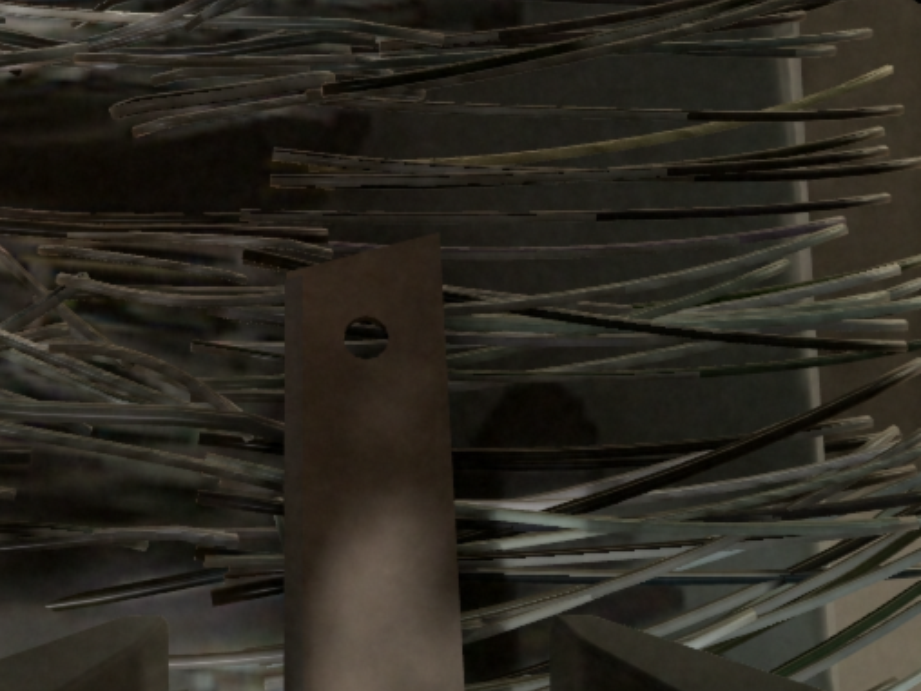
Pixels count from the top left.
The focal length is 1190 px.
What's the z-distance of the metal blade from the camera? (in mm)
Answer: Around 125 mm.
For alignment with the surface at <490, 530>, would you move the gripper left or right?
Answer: Right, judging by the image.
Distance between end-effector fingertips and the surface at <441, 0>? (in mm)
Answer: It's 97 mm.
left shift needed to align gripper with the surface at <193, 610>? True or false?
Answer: True.
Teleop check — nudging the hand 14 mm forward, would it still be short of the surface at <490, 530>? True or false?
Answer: True.
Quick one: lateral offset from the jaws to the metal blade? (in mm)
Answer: Looks like 3 mm right.
